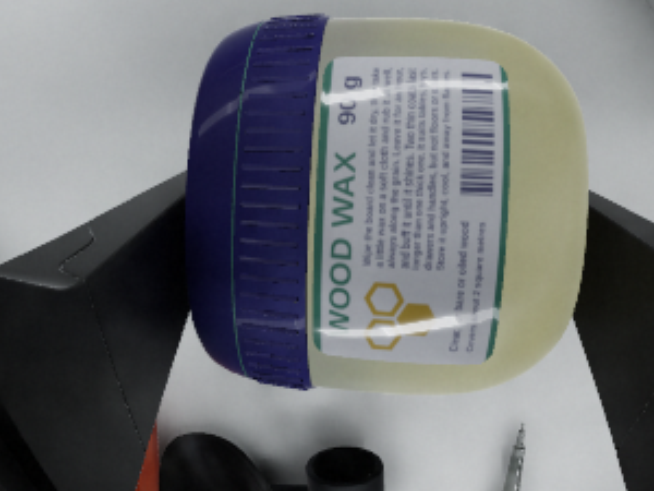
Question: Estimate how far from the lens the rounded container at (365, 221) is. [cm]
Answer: The rounded container at (365, 221) sits about 8.0 centimetres away.

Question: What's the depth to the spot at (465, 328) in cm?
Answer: About 8.0 centimetres.

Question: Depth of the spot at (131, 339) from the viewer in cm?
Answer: Estimated at 7.4 centimetres.

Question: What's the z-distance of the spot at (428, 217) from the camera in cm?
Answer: 7.8 centimetres.

